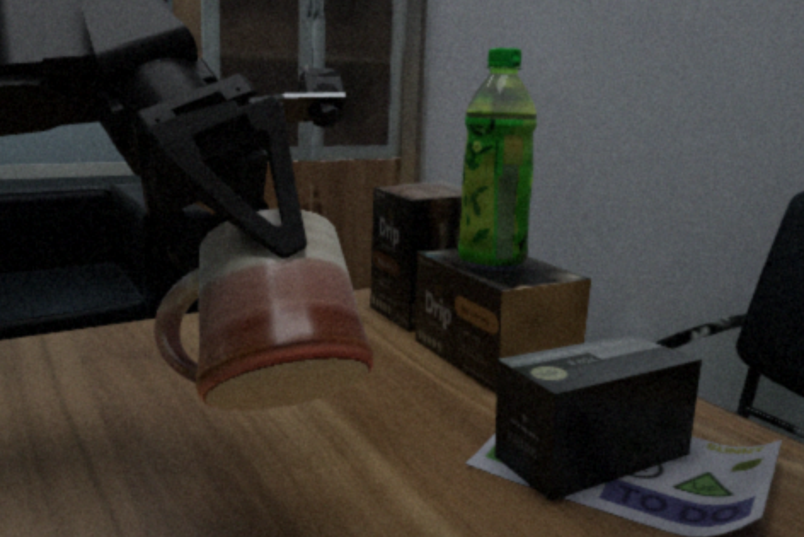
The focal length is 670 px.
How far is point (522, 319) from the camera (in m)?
0.582
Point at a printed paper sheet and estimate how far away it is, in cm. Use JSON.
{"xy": [682, 507], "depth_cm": 43.3}
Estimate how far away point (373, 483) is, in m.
0.451
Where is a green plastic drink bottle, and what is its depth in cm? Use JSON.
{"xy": [510, 145], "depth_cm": 59.8}
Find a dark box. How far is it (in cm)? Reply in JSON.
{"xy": [629, 427], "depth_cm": 45.7}
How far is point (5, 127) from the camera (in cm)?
38.4
